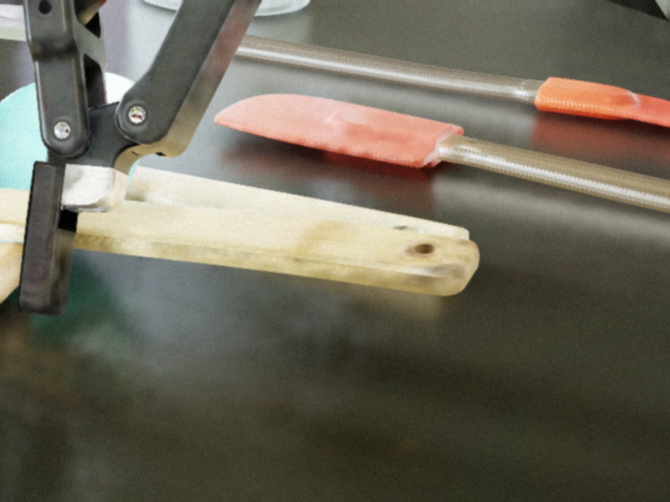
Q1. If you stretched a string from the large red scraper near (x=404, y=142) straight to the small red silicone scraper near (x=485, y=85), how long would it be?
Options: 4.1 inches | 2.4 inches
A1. 4.1 inches

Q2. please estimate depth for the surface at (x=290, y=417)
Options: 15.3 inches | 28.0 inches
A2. 15.3 inches

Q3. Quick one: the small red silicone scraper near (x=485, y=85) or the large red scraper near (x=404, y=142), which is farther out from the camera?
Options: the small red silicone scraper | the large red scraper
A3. the small red silicone scraper

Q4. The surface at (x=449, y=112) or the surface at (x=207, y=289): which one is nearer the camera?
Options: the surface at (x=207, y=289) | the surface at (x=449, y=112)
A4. the surface at (x=207, y=289)

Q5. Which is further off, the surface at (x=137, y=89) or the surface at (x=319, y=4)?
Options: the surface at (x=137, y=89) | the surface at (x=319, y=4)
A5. the surface at (x=319, y=4)

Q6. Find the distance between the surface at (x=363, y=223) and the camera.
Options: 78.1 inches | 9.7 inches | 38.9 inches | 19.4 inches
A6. 19.4 inches

